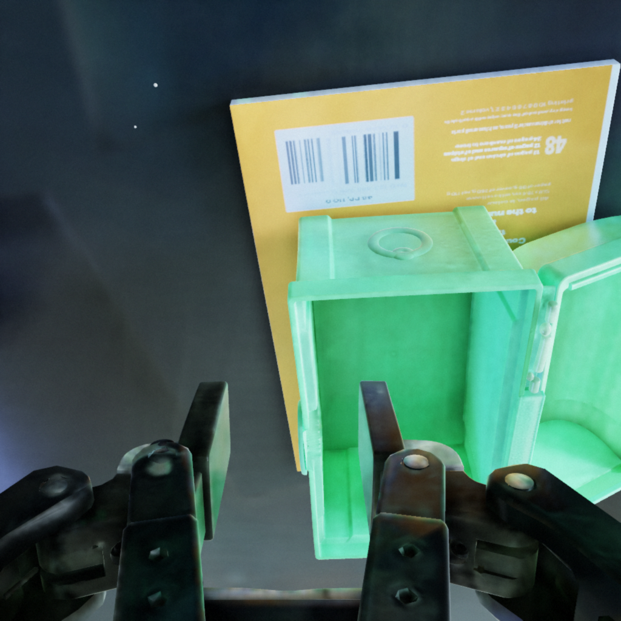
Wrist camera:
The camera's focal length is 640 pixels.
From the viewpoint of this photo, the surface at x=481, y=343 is 25.3 centimetres away.
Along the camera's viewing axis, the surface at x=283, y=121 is 22.3 centimetres out.
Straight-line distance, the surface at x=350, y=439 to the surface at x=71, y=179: 17.1 centimetres.
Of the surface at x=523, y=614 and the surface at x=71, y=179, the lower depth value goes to the surface at x=523, y=614.
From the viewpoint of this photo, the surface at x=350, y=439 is 31.1 centimetres away.
